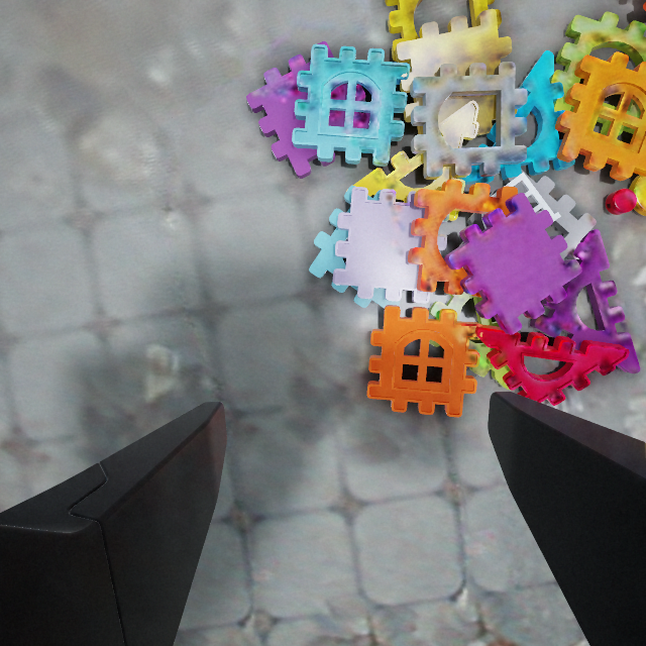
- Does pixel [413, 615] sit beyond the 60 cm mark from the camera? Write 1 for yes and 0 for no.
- 0
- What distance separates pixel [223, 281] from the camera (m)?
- That's 0.257 m.
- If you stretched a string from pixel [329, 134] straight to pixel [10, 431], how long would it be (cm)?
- Close to 23.1 cm.
